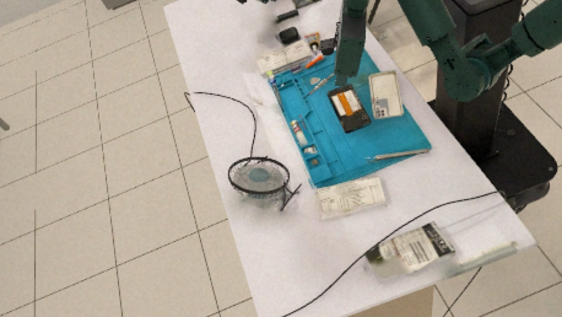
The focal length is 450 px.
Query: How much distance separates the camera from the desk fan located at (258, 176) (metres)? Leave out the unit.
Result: 1.10
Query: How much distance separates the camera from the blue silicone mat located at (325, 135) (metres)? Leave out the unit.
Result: 1.22
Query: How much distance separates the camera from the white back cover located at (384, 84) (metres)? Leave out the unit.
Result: 1.27
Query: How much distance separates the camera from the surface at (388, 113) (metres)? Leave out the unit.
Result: 1.21
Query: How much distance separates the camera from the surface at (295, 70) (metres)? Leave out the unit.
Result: 1.38
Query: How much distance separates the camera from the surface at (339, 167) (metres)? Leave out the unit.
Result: 1.15
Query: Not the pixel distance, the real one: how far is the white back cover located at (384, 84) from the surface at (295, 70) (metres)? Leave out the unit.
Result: 0.28
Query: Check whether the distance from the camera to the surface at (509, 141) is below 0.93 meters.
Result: no
